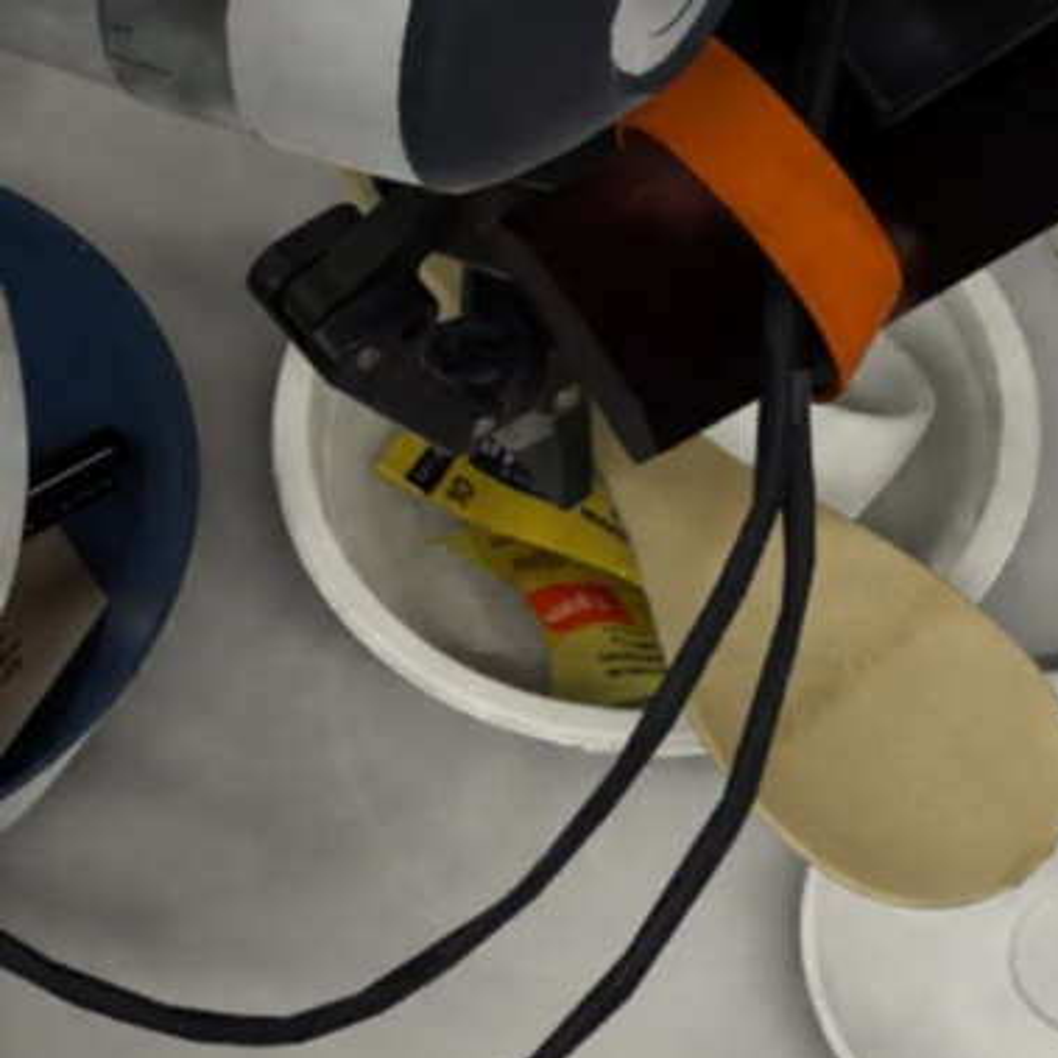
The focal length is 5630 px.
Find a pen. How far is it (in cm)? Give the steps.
Location: (104, 453)
Edges: (52, 452), (83, 507)
Size in the image = √((83 - 52)² + (507 - 452)²) = 63 px
Actual size ≈ 1.3 cm
Depth = focal length · actual size / size in the image = 5630 · 1.3 / 63 = 116.2 cm
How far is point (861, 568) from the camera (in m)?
1.052
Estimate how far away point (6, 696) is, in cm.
115.8
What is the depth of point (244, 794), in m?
1.163
